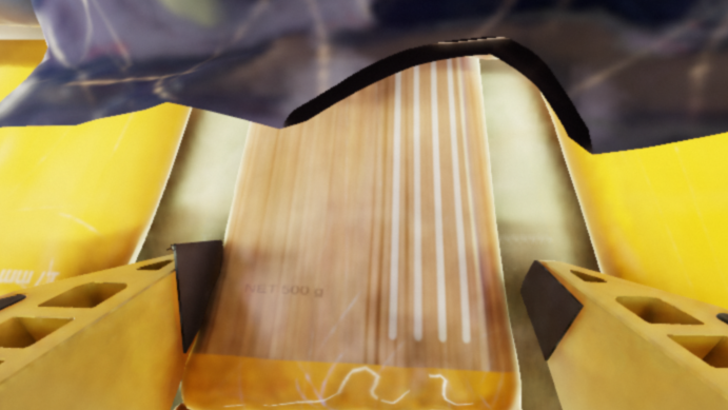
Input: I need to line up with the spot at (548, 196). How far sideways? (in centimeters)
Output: Right 6.3 cm
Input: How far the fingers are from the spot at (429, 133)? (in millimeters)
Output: 44 mm
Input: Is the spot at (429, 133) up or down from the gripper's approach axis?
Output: Up
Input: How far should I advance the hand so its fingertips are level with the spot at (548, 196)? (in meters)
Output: 0.030 m
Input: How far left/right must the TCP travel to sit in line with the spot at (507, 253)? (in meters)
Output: Right 0.045 m
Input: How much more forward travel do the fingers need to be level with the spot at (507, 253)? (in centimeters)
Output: 1.4 cm
